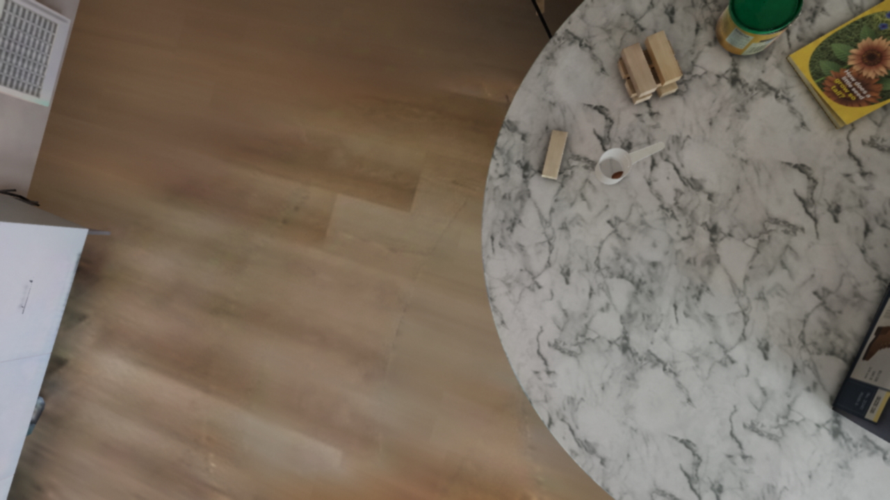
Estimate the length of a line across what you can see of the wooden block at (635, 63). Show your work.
Real size: about 7.7 cm
Endpoints: (629, 46), (648, 93)
Apparent size = sqrt((648 - 629)^2 + (93 - 46)^2) = 51 px
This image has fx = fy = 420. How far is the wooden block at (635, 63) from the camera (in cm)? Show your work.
Depth = focal length * real size / apparent size = 420 * 7.7 / 51 = 63.4 cm
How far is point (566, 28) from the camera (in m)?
0.697
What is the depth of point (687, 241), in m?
0.646
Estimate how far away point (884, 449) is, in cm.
58.3
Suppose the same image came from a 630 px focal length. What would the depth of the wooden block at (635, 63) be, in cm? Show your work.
Depth = focal length * real size / apparent size = 630 * 7.7 / 51 = 95.1 cm
